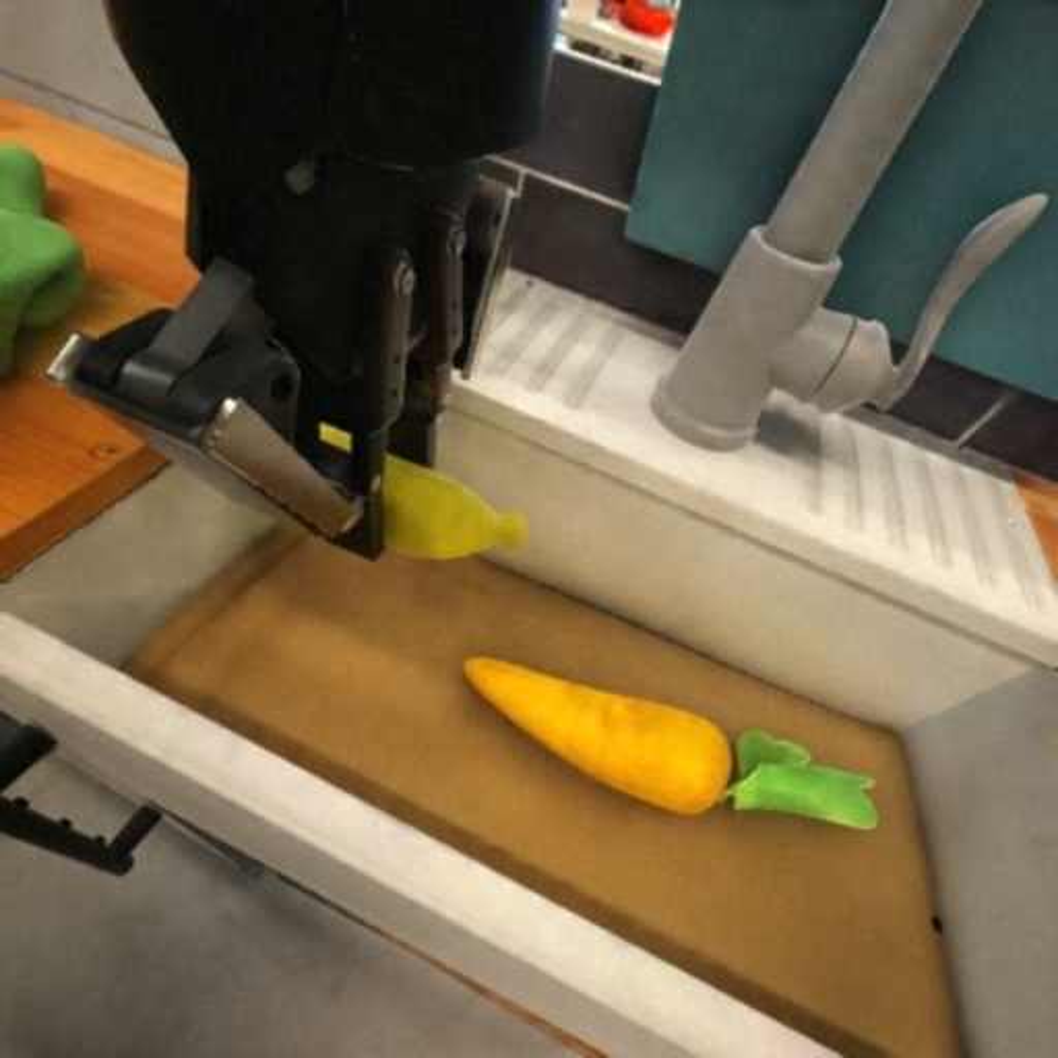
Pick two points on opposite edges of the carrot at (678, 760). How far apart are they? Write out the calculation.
Actual span ≈ 14.5 cm
Edges: (500, 710), (875, 816)
Apparent span = sqrt((875 - 500)^2 + (816 - 710)^2) = 390 px
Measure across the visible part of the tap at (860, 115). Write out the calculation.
Actual span ≈ 2.2 cm
Edges: (835, 100), (900, 138)
Apparent span = sqrt((900 - 835)^2 + (138 - 100)^2) = 75 px
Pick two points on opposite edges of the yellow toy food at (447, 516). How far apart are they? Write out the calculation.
Actual span ≈ 2.8 cm
Edges: (432, 557), (460, 484)
Apparent span = sqrt((460 - 432)^2 + (557 - 484)^2) = 78 px
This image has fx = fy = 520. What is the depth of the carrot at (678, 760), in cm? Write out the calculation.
Depth = focal length * actual span / apparent span = 520 * 14.5 / 390 = 19.3 cm
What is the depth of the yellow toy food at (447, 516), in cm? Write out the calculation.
Depth = focal length * actual span / apparent span = 520 * 2.8 / 78 = 18.7 cm
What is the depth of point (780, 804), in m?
0.189
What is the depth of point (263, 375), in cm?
8.8
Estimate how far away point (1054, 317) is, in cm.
19.7
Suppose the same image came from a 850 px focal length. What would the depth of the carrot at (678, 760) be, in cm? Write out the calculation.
Depth = focal length * actual span / apparent span = 850 * 14.5 / 390 = 31.6 cm
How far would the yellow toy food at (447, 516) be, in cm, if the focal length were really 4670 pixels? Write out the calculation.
Depth = focal length * actual span / apparent span = 4670 * 2.8 / 78 = 167.6 cm
